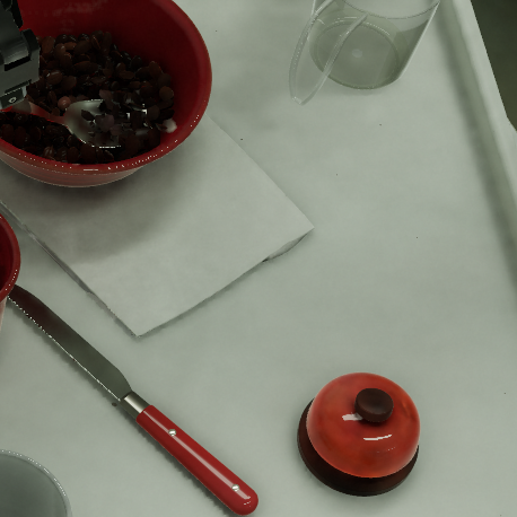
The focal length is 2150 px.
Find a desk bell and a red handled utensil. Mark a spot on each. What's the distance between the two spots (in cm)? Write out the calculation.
Desk bell: pixel (377, 454), depth ≈ 121.4 cm
Red handled utensil: pixel (244, 506), depth ≈ 120.7 cm
Gap in the image plane ≈ 8.0 cm
Depth gap = 121.4 - 120.7 = 0.7 cm
Straight-line distance = √(gap in the image plane² + depth gap²) = √(8.0² + 0.7²) = 8.0 cm
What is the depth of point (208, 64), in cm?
132.0
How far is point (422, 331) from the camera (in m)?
1.309
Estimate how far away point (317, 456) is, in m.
1.233
